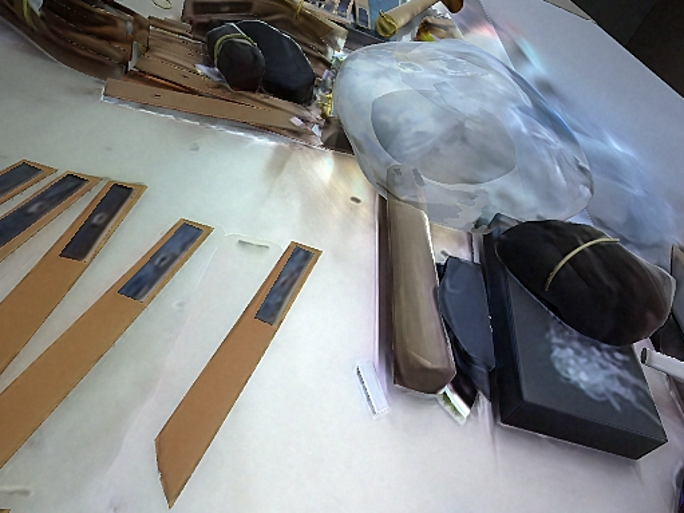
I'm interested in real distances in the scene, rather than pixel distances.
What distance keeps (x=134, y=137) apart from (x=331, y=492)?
222 mm

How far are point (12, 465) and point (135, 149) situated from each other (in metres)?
0.173

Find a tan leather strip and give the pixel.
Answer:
(99, 327)

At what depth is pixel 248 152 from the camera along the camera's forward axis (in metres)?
0.293

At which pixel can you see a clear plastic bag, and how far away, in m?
[475,127], 0.252 m

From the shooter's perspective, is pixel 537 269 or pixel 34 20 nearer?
pixel 537 269

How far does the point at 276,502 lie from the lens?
15.5 centimetres

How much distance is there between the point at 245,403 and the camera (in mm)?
175

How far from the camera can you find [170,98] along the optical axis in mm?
295

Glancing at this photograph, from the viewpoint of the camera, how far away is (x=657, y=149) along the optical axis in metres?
0.618

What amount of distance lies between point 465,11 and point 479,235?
0.746 meters

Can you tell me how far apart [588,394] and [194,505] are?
0.558 feet

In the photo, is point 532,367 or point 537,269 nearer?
point 532,367

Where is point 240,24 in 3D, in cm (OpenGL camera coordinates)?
(-8.0, 18.3, -35.0)

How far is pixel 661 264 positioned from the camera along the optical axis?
0.369 meters

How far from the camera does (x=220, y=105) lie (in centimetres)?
30.2

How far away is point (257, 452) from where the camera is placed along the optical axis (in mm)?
164

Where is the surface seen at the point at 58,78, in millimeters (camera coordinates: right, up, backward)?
(-177, 112, -287)

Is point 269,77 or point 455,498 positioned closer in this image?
point 455,498
